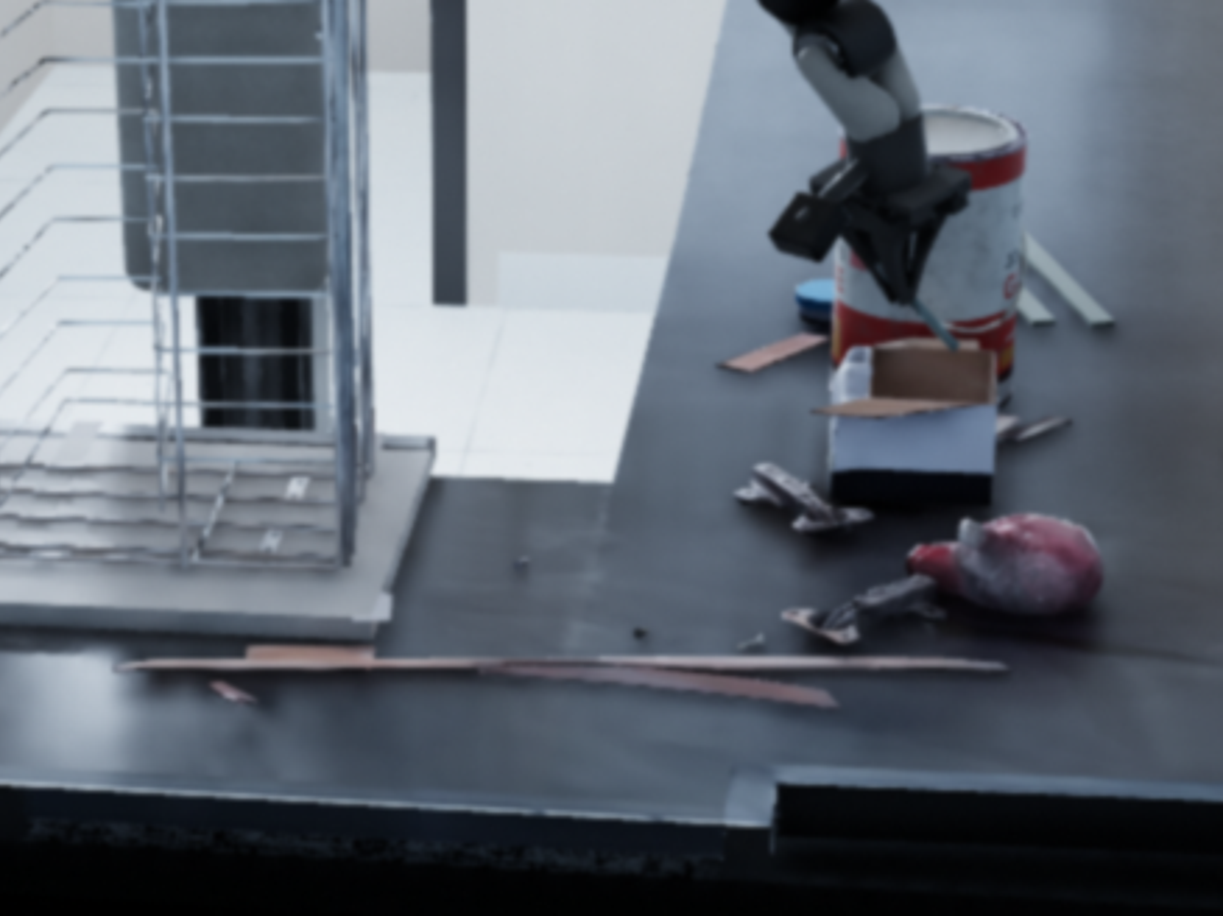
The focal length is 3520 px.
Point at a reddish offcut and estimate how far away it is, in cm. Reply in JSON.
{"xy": [816, 696], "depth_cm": 232.7}
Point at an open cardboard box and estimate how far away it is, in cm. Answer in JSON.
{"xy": [892, 439], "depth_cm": 260.4}
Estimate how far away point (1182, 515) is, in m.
2.586
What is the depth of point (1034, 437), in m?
2.729
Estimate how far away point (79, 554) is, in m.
2.541
